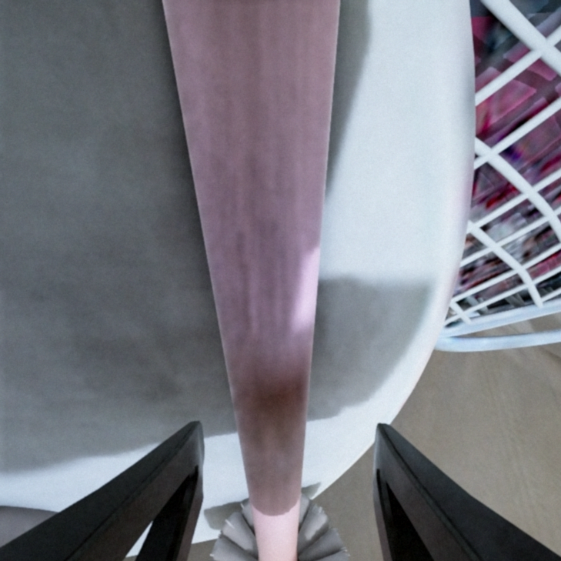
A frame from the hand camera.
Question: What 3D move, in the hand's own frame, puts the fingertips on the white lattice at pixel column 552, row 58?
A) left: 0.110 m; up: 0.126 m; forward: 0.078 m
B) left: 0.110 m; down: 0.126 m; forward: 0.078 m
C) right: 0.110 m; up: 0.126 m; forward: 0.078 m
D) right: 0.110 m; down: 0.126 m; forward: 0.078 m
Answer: C) right: 0.110 m; up: 0.126 m; forward: 0.078 m

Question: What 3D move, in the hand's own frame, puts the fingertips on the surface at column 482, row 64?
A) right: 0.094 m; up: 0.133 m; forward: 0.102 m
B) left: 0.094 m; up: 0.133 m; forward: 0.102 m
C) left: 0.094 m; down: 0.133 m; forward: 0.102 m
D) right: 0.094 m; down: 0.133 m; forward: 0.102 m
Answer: A) right: 0.094 m; up: 0.133 m; forward: 0.102 m

